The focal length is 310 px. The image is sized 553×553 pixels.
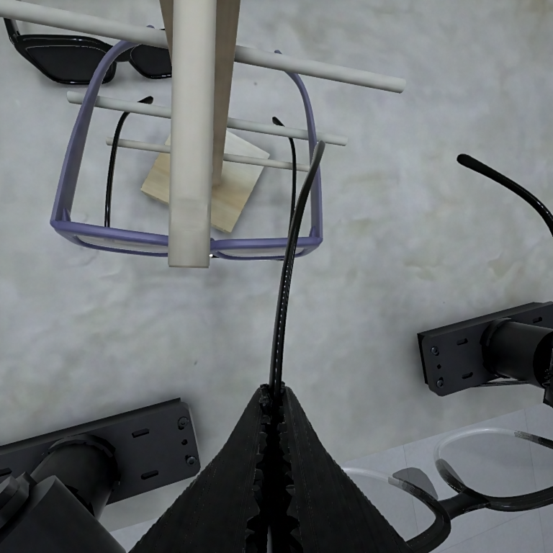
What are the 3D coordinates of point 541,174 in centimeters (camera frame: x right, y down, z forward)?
(35.3, -13.6, 41.1)

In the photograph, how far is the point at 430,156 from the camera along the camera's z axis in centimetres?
37.4

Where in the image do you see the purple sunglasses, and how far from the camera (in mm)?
[78, 232], 152 mm

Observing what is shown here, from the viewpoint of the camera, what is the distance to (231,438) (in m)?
0.064

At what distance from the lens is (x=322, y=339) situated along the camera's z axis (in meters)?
0.348

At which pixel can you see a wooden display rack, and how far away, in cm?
[204, 180], 5.8 cm

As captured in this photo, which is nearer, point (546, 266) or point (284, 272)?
point (284, 272)

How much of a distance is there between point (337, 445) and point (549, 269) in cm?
36.6

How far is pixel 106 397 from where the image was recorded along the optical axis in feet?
0.986

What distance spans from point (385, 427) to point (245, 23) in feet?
1.558

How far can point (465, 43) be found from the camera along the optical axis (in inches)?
15.02

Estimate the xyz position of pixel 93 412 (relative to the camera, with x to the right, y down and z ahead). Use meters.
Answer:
(-0.176, 0.131, 0.298)

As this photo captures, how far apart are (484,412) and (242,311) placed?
341 mm

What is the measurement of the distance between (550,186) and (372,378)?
35.5cm

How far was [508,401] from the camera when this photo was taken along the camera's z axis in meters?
0.406

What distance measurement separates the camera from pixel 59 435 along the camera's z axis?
0.272 meters

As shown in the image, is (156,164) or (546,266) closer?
(156,164)

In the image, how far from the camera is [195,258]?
57mm

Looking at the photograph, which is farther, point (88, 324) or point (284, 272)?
point (88, 324)
